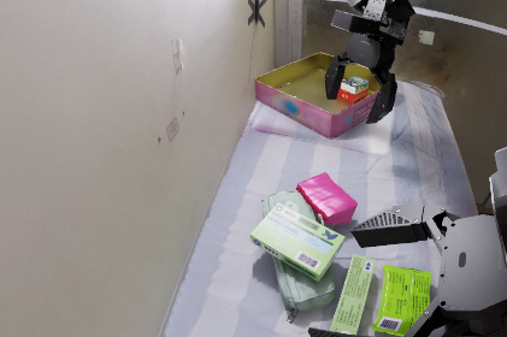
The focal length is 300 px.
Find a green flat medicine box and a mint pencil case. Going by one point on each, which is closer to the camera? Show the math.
Green flat medicine box: at (279, 230), depth ≈ 45.3 cm
Mint pencil case: at (310, 295), depth ≈ 40.4 cm
Depths: 40.4 < 45.3
Closer: mint pencil case
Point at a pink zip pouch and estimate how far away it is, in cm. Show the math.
Location: (317, 191)
Edges: (313, 177), (346, 223)
Apparent size = √((346 − 313)² + (223 − 177)²) = 57 px
Real size ≈ 10.4 cm
Depth = focal length × real size ÷ apparent size = 300 × 10.4 ÷ 57 = 54.7 cm
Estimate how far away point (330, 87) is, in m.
0.616
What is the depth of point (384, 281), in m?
0.428
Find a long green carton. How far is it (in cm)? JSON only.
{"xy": [361, 277], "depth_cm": 42.0}
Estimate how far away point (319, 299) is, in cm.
40.3
